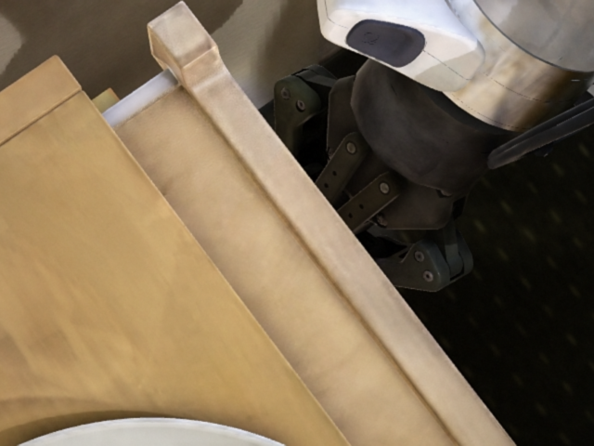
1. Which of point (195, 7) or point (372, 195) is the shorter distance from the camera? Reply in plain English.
point (372, 195)
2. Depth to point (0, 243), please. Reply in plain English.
Its depth is about 35.9 in.
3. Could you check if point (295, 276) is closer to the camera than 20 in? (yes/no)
no
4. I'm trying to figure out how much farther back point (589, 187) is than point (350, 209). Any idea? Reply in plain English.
About 25.8 in further away.
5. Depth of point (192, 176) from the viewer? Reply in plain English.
Looks like 37.7 in.
